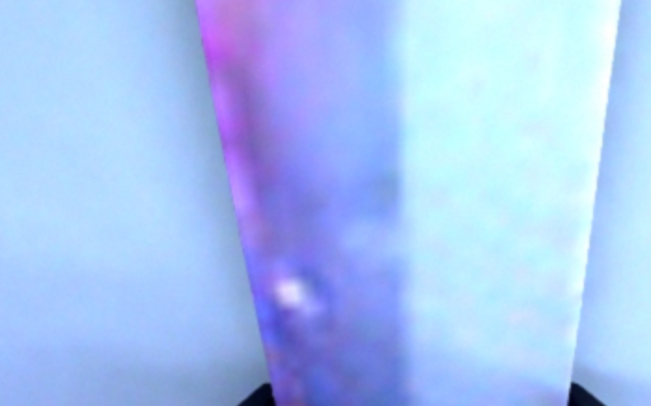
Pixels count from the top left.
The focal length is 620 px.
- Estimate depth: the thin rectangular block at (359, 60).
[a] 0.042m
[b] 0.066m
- b
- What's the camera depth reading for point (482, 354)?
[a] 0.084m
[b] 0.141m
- a
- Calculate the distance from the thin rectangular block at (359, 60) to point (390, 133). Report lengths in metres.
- 0.009m
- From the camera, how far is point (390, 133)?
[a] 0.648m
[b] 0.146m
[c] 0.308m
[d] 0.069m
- d
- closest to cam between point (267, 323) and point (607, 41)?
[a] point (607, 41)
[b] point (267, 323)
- a
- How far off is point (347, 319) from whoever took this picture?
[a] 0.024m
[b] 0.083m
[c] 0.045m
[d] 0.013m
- b
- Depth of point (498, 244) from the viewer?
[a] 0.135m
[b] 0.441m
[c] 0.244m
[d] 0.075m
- d
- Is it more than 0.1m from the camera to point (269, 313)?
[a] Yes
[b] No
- b
